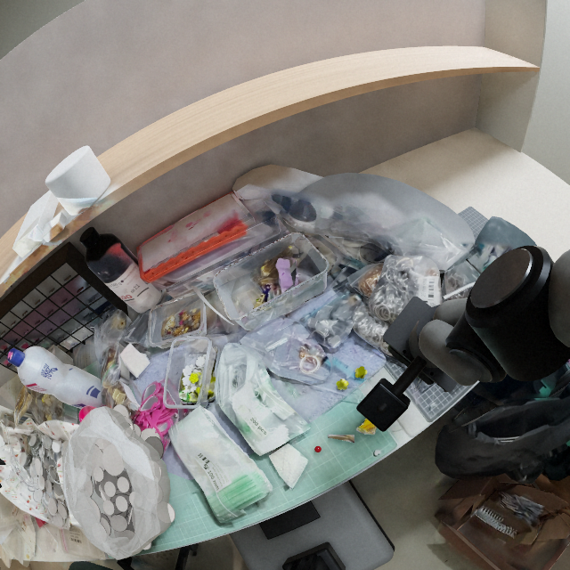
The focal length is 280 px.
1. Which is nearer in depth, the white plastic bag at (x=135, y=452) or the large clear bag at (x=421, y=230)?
white plastic bag
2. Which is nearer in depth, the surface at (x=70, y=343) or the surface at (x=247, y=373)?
surface at (x=247, y=373)
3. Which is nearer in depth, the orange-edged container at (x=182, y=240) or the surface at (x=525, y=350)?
surface at (x=525, y=350)
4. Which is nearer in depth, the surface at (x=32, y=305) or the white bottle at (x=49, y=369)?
white bottle at (x=49, y=369)
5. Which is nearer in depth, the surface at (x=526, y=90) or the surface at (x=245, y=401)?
surface at (x=245, y=401)
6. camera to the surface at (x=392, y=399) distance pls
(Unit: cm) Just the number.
25.1
